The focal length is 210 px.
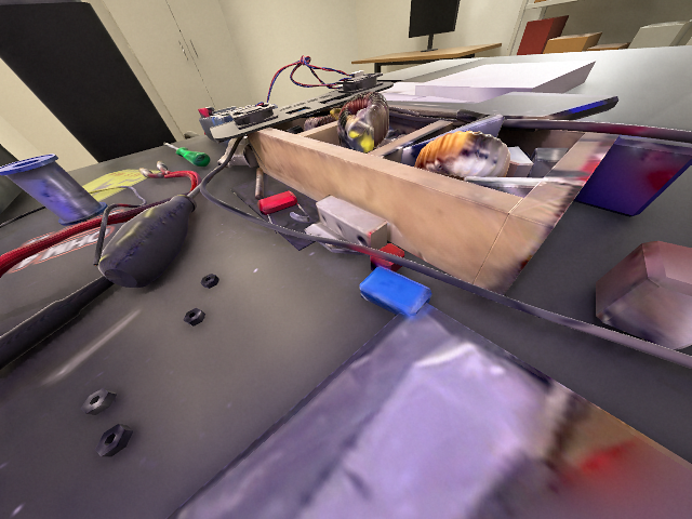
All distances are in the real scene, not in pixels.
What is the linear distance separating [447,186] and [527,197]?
29 millimetres

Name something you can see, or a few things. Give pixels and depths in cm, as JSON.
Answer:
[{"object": "blue capacitor", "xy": [388, 288], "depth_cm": 10.0}, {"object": "black panel", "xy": [267, 117], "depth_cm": 20.6}, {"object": "blue solder spool", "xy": [56, 188], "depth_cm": 19.0}, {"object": "ring transformer", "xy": [358, 129], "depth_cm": 14.5}, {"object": "black nut", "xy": [107, 443], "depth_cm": 7.6}, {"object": "red audio cable", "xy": [25, 251], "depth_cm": 11.8}]

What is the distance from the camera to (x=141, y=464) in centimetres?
7.3

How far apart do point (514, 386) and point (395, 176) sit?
96mm

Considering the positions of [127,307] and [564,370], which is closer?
[564,370]

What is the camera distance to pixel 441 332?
0.086 m

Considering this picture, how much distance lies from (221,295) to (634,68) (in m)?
0.792

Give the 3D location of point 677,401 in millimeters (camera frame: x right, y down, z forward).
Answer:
(109, 47, 69)

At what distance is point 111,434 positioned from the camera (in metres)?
0.077

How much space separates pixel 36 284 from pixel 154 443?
172mm

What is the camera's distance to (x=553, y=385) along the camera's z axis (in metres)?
0.070

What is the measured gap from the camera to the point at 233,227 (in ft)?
0.560

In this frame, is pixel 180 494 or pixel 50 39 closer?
pixel 180 494

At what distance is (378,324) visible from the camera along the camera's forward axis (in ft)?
0.324

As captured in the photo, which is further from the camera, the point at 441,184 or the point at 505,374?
the point at 441,184

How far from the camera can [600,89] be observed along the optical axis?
33.1 centimetres

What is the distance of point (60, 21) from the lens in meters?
0.303

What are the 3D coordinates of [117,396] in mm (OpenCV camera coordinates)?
(-98, 59, 89)
